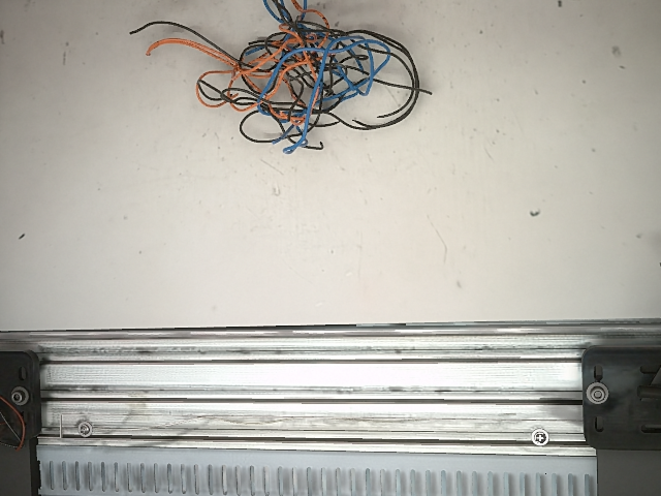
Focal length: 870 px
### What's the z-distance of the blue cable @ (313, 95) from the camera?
~53.4 cm

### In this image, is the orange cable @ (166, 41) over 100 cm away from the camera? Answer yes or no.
No

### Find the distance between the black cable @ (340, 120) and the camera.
~61.0 cm

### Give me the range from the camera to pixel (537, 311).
~60.9 cm

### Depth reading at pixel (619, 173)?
~59.4 cm

